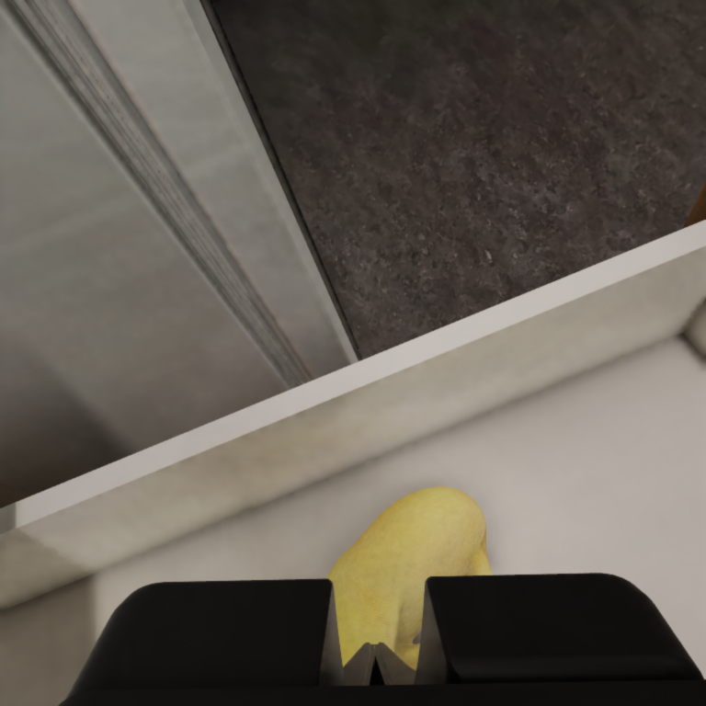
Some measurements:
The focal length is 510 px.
[INFO] 3D dist the point at <553, 97> to the point at <12, 130>: 161.9 cm.
[INFO] the point at <587, 351> observed depth: 29.0 cm.
[INFO] the point at <553, 97> to the point at <540, 544> depth separation: 122.8 cm.
[INFO] depth reading for the point at <62, 189>: 24.0 cm.
[INFO] the point at <390, 122> depth: 159.9 cm.
[INFO] how much farther the point at <546, 186> is than the point at <12, 130>: 112.5 cm.
